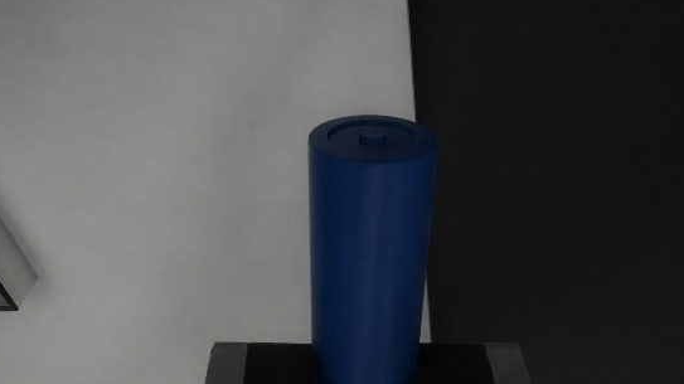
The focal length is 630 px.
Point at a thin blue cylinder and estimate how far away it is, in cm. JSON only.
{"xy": [376, 184], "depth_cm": 6.7}
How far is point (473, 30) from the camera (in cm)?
12.5
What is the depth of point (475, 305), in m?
0.177
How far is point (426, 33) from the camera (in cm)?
12.6
